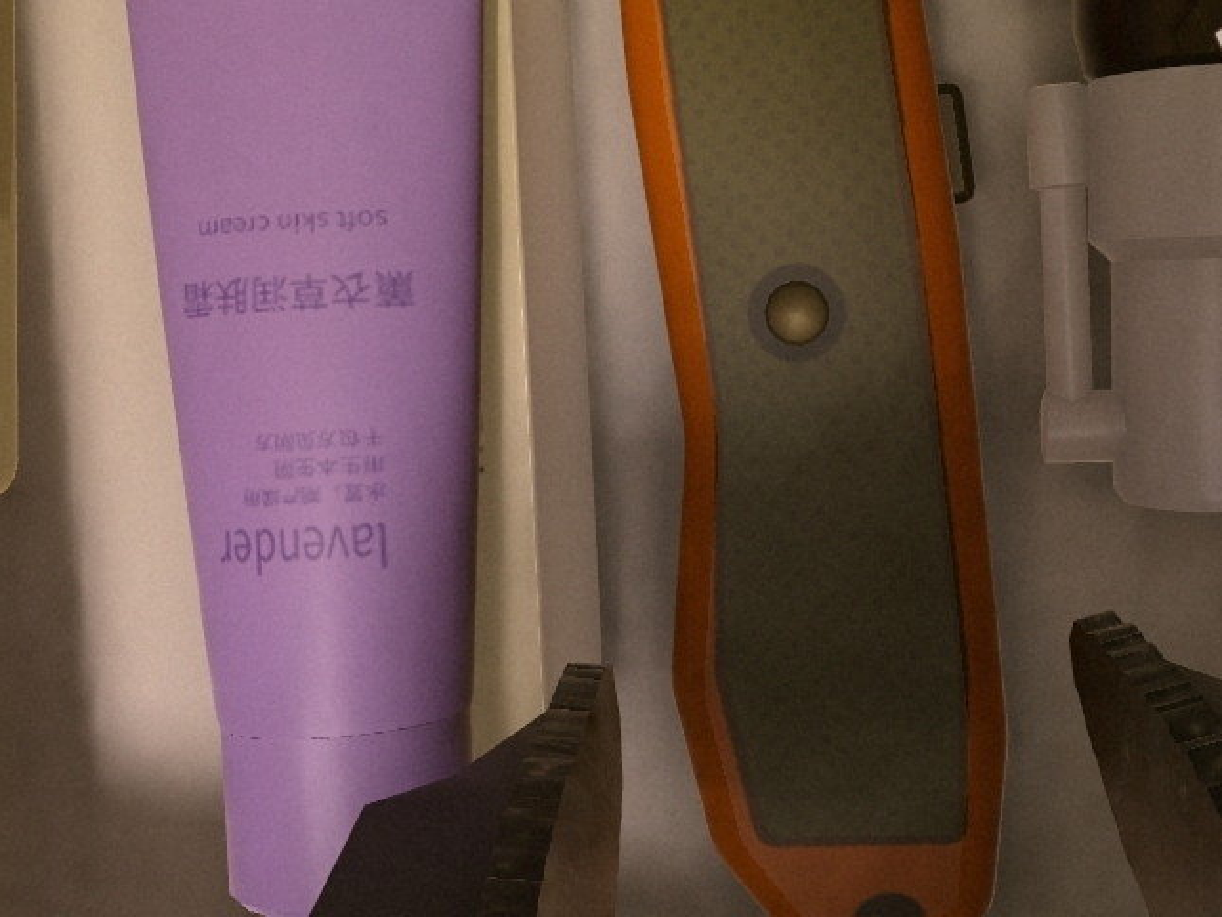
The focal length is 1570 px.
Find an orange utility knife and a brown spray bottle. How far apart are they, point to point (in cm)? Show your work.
Orange utility knife: pixel (841, 446), depth ~ 15.4 cm
Brown spray bottle: pixel (1068, 417), depth ~ 15.1 cm
Offset in the image plane ~ 2.2 cm
Depth offset = 15.4 - 15.1 = 0.3 cm
Distance = sqrt(offset in the image plane**2 + depth offset**2) = sqrt(2.2**2 + 0.3**2) = 2.2 cm
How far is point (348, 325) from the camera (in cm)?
13.4
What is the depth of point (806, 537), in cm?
15.5
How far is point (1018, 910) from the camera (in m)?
0.18
